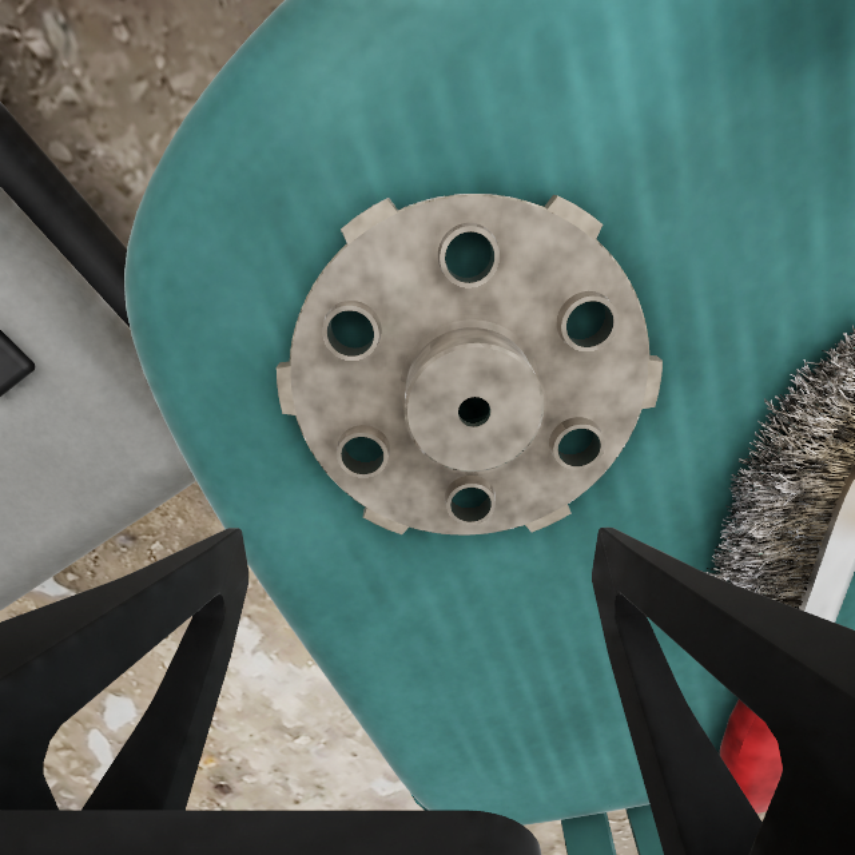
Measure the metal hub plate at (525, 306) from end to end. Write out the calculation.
Physical span ≈ 12.7 cm
Edges: (279, 364), (662, 364)
Span in the image = 662 - 279 = 383 px
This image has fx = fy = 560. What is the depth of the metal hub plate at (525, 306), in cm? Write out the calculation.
Depth = focal length · physical span / span in the image = 560 · 12.7 / 383 = 18.6 cm
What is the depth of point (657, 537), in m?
0.224
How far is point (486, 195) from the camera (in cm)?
16.4
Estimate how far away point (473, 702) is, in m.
0.262
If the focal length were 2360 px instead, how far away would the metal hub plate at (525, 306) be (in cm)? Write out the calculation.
Depth = focal length · physical span / span in the image = 2360 · 12.7 / 383 = 78.3 cm
